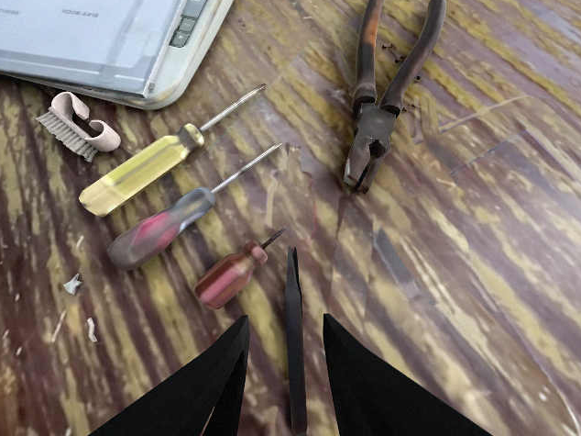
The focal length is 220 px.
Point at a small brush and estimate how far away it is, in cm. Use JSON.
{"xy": [58, 119], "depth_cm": 17.8}
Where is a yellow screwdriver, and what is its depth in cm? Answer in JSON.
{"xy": [100, 203], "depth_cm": 15.4}
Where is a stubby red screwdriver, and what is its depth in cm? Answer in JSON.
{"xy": [232, 276], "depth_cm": 13.4}
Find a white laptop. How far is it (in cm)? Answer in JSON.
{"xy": [195, 26], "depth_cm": 19.8}
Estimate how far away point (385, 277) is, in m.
0.15
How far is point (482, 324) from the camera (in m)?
0.14
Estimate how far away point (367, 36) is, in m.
0.19
